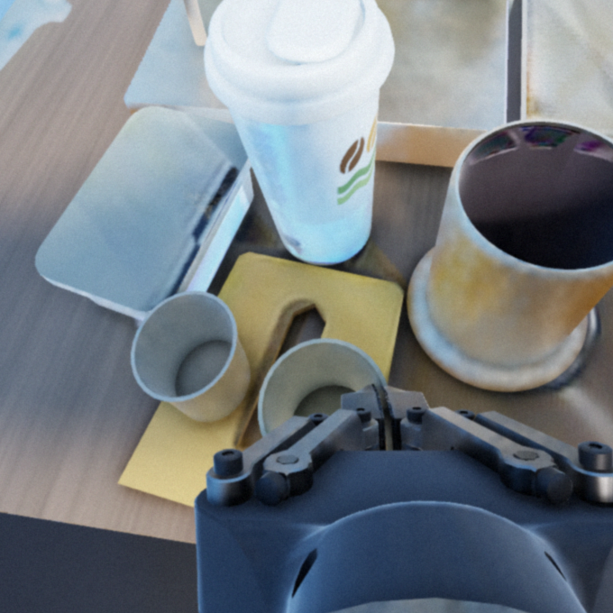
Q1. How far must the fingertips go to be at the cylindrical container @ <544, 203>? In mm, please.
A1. 162 millimetres.

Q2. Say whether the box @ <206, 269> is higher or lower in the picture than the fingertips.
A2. Higher.

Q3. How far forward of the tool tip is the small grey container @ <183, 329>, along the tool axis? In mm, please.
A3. 86 millimetres.

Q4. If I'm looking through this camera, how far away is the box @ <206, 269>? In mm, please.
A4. 367 millimetres.

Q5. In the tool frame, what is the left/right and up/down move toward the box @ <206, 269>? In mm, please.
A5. 105 millimetres to the left, 39 millimetres up.

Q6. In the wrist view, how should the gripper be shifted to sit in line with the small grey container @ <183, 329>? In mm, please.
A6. 109 millimetres to the left, 7 millimetres up.

